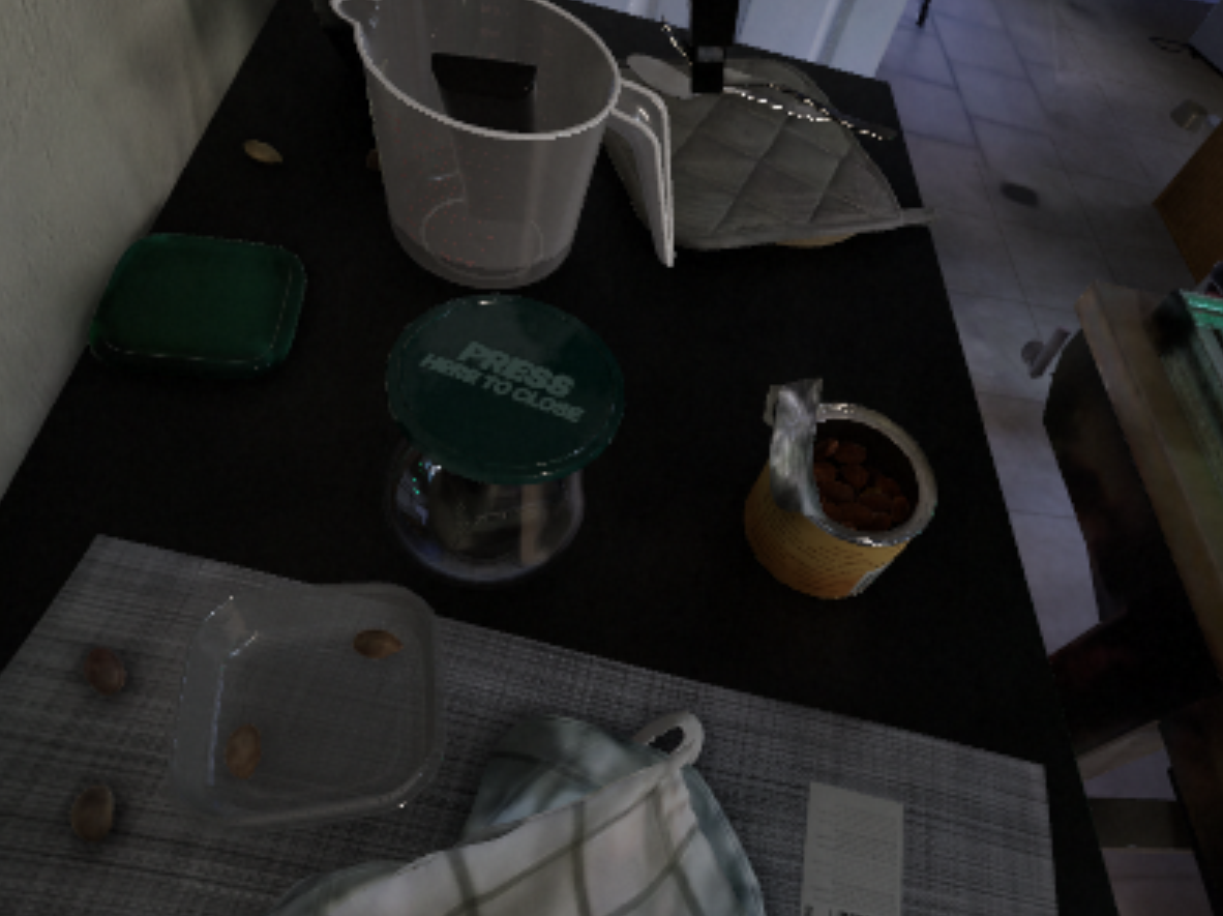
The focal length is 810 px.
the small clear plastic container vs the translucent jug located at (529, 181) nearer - The small clear plastic container
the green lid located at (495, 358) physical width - 8.6 cm
